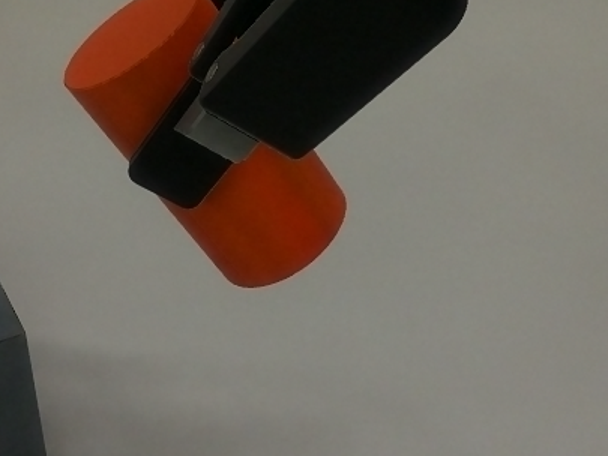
The z-distance from the camera to the surface at x=24, y=189 is 50.2 centimeters.
Of the surface at x=240, y=176 and the surface at x=239, y=104, the lower depth value goes to the surface at x=239, y=104.
Comparing the surface at x=473, y=15 with the surface at x=132, y=354, the object at greater depth is the surface at x=473, y=15.
The distance from the camera to the surface at x=475, y=300 is 46.1 centimeters.
The surface at x=403, y=326 is at a depth of 44.5 centimeters.
A string stretched from the surface at x=24, y=189 to the surface at x=239, y=104 would measure 32.3 centimeters.
Going straight from the surface at x=475, y=300 to the surface at x=403, y=326 covers 4.1 centimeters.
The distance of the surface at x=132, y=354 from the surface at x=473, y=15 is about 38.4 centimeters.
